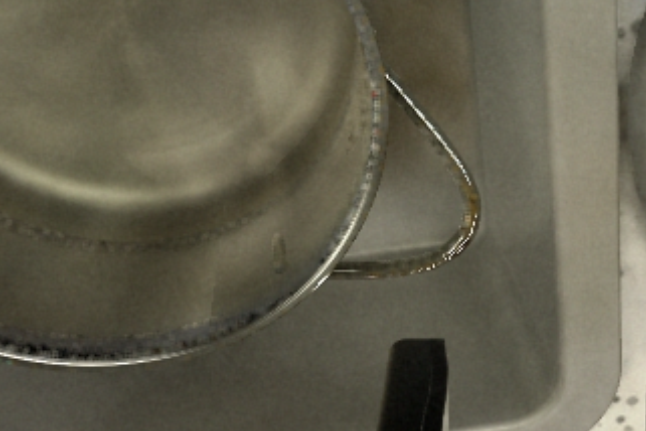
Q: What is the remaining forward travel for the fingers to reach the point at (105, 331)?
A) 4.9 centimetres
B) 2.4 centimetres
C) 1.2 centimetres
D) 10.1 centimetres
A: D
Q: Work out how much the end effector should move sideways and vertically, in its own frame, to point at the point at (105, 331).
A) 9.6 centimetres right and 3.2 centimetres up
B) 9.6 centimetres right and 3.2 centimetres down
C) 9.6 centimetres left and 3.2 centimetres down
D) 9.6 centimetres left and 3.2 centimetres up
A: C
